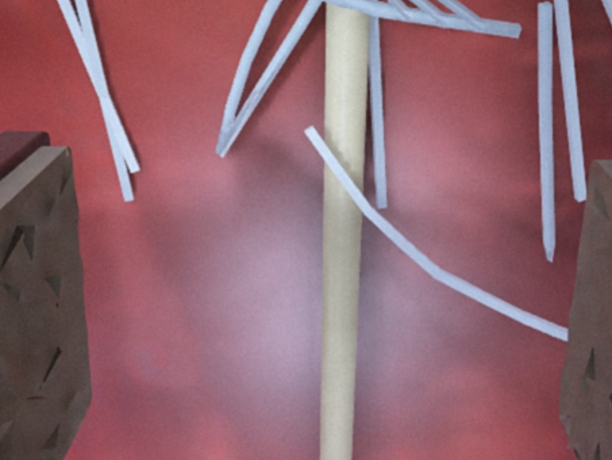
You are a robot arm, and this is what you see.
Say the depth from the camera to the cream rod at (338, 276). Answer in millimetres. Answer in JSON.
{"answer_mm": 118}
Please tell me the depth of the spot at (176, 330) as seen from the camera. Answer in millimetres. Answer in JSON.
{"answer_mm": 131}
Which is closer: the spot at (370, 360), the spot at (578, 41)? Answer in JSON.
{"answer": "spot at (578, 41)"}
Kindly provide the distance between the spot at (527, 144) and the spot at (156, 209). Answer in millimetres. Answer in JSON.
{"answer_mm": 49}
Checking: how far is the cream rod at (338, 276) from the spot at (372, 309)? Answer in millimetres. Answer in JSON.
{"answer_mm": 12}
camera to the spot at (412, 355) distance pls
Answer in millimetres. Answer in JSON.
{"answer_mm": 132}
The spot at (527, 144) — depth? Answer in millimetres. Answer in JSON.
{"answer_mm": 112}
